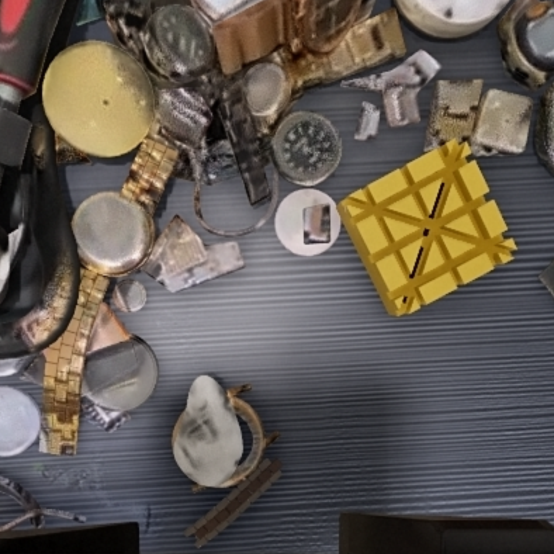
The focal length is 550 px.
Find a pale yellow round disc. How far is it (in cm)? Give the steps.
Position in the image: (96, 94)
Edge pixels: (99, 41), (99, 157)
Size in the image = 157 - 41 = 116 px
Real size ≈ 4.0 cm
Depth = focal length * real size / size in the image = 550 * 4.0 / 116 = 19.0 cm
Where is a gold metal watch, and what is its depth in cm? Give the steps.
Position in the image: (130, 235)
Edge pixels: (54, 454), (129, 170)
Size in the image = sqrt((129 - 54)^2 + (454 - 170)^2) = 294 px
Real size ≈ 11.9 cm
Depth = focal length * real size / size in the image = 550 * 11.9 / 294 = 22.3 cm
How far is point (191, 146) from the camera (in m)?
0.207
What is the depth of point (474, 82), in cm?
21.5
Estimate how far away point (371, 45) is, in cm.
21.1
